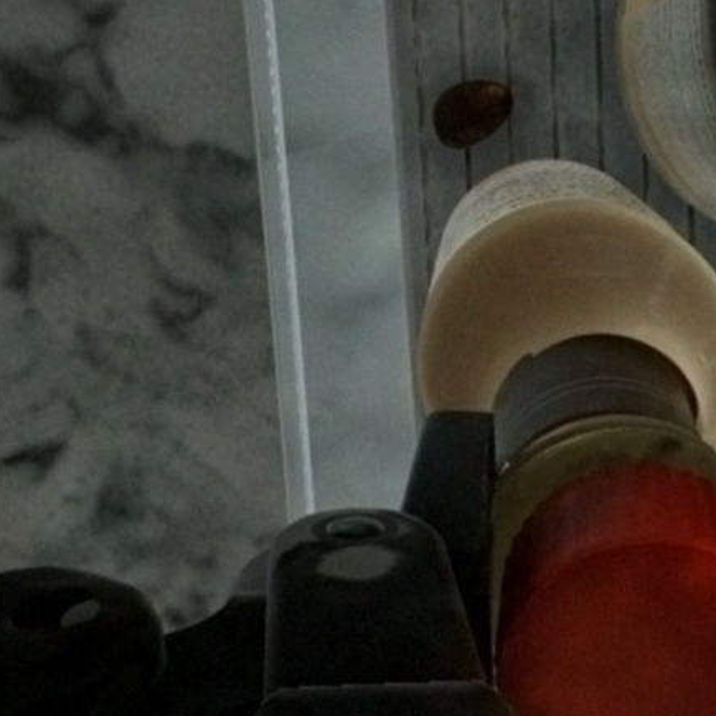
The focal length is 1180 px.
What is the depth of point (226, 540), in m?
0.29
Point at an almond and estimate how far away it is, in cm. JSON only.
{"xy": [480, 99], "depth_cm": 25.3}
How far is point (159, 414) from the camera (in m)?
0.28
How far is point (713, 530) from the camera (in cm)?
9.3
